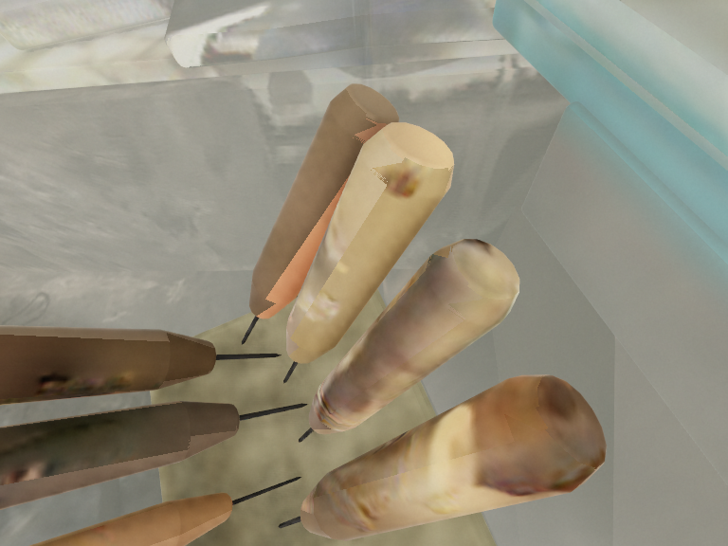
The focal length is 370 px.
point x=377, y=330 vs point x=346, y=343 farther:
Point x=346, y=343.
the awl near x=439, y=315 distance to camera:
68 mm.
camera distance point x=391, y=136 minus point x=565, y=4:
33 mm.
